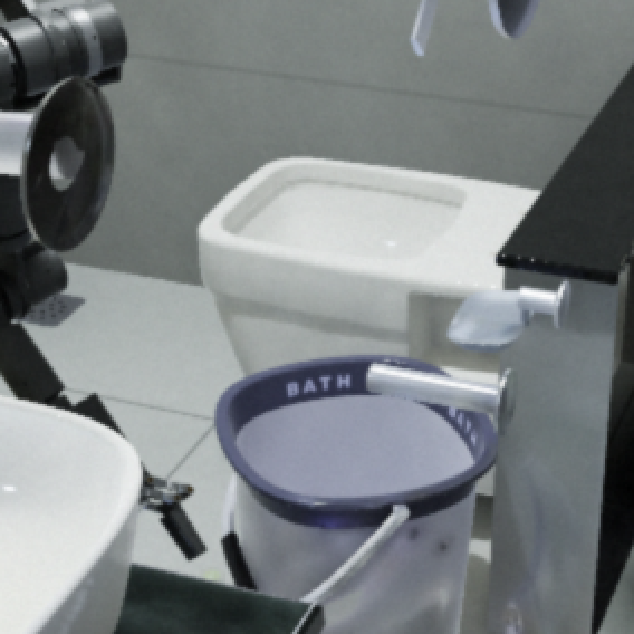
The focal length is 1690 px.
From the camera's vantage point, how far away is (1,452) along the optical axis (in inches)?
41.87

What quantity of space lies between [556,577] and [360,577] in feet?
0.972

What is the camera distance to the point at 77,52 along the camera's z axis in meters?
1.577

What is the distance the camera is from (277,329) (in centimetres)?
235.0

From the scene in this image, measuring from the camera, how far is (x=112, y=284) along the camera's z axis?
3150 millimetres

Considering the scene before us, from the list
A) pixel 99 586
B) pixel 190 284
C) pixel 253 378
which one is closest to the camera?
pixel 99 586

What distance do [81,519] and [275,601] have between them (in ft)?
0.482

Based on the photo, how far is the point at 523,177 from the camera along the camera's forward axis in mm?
2788

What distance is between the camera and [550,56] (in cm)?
267.7

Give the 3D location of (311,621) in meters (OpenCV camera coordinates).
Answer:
(-0.003, 0.193, 1.072)

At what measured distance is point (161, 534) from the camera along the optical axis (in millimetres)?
2438

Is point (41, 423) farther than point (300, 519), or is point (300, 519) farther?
point (300, 519)

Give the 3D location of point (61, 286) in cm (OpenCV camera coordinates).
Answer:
(-26.5, -3.1, 177.2)

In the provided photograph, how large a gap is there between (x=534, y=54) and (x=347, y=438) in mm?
792

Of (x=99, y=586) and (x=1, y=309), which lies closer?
(x=99, y=586)

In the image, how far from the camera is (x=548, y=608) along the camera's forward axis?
2.175m

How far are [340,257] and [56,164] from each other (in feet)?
5.182
